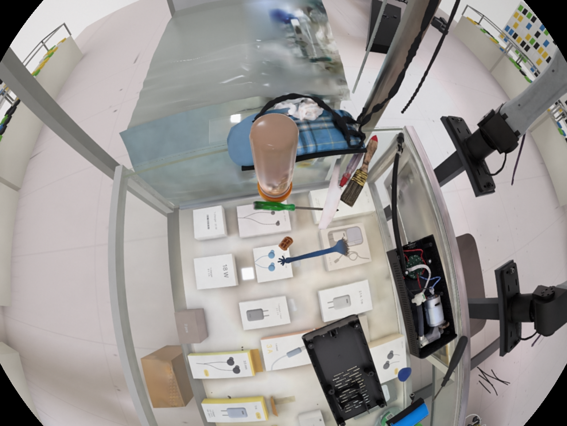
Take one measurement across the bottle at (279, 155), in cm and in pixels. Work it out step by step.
Actual span ≈ 4.8 cm
Edges: (252, 152), (295, 158)
Span in pixels = √((295 − 252)² + (158 − 152)²) = 43 px
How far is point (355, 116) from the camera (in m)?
1.323
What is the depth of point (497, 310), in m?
0.295
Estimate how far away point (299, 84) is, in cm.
48.5
